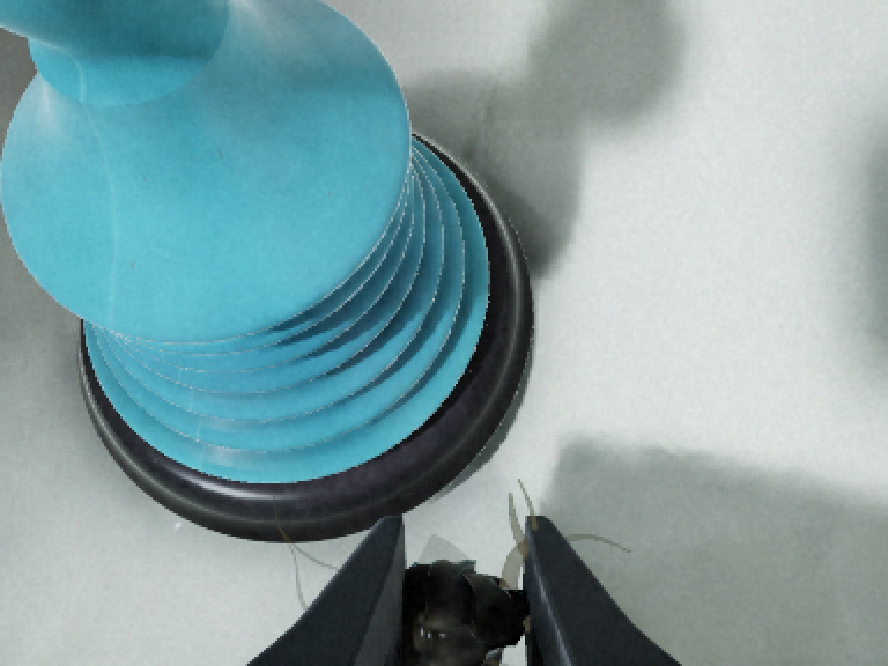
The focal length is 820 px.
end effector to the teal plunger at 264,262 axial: 1 centimeter
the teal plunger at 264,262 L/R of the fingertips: Left
